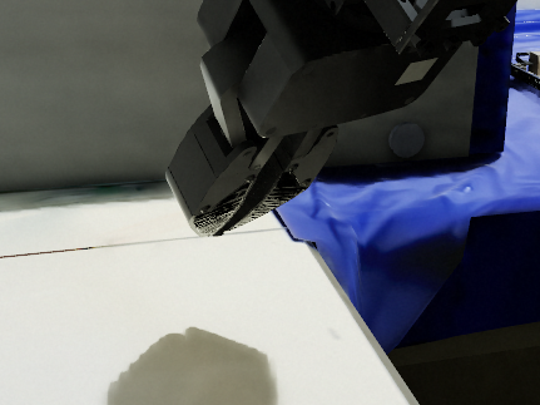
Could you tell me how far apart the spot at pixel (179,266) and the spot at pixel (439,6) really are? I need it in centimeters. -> 29.2 centimetres
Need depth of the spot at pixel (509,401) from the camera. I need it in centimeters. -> 142.7 centimetres
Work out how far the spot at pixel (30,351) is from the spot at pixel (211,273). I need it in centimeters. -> 11.5 centimetres
